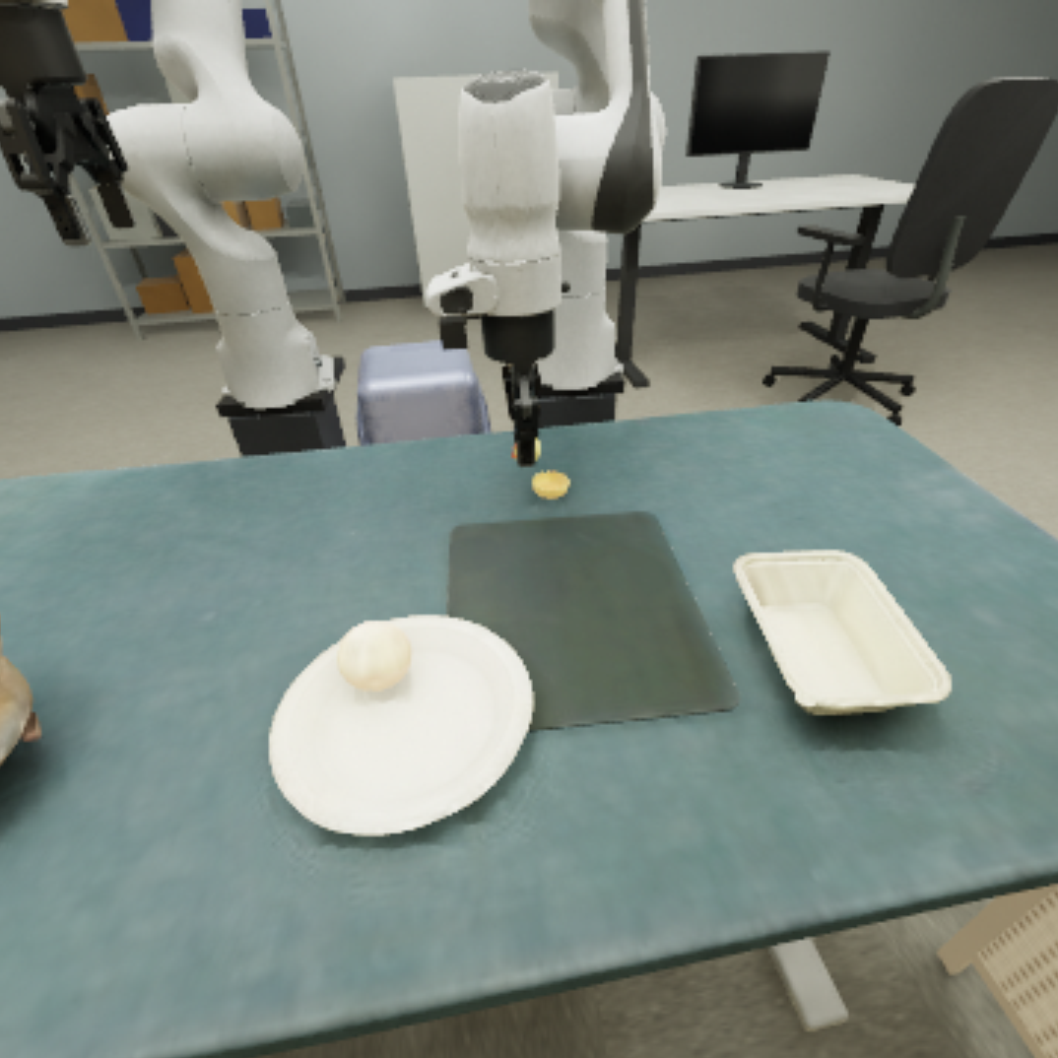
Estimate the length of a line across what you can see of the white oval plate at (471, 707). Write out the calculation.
True size: about 20.3 cm
Edges: (275, 777), (527, 673)
Size in the image = sqrt((527 - 275)^2 + (777 - 673)^2) = 273 px
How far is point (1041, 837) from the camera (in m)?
0.398
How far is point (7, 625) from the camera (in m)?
0.593
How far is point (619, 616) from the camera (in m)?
0.572
